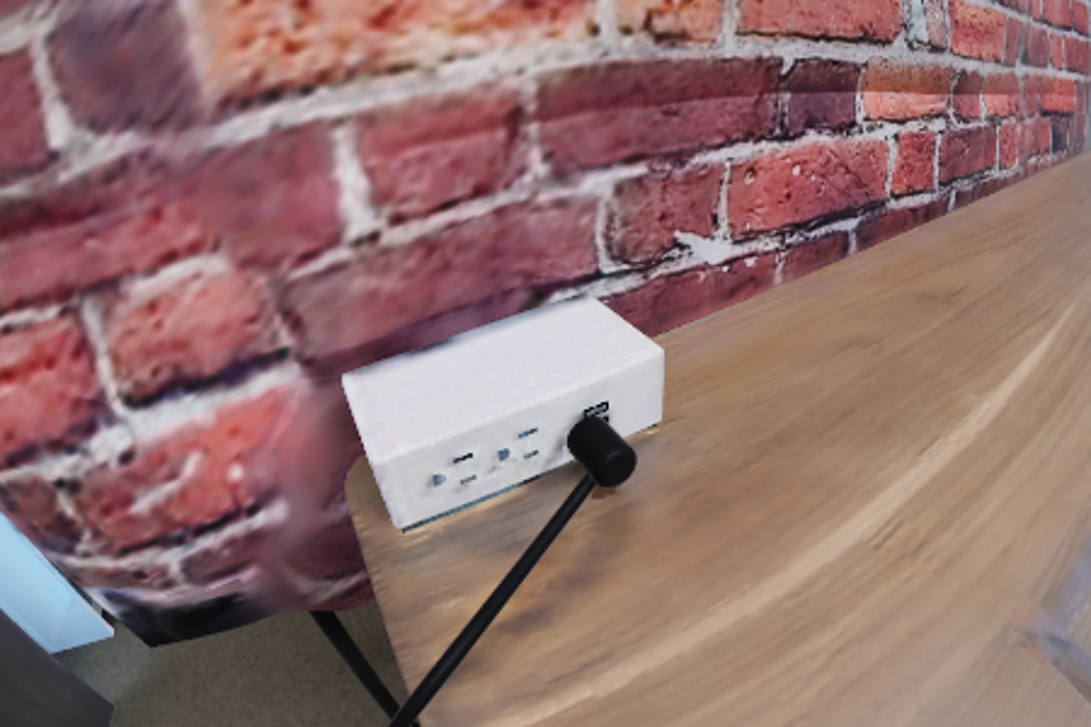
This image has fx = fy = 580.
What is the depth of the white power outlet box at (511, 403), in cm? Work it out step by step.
Actual size ≈ 13.7 cm
Edge pixels: (366, 455), (664, 349)
Size in the image = √((664 - 366)² + (455 - 349)²) = 316 px
Distance from the camera = focal length · actual size / size in the image = 580 · 13.7 / 316 = 25.1 cm
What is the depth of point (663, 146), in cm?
30.8
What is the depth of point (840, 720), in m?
0.139
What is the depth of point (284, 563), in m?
0.330
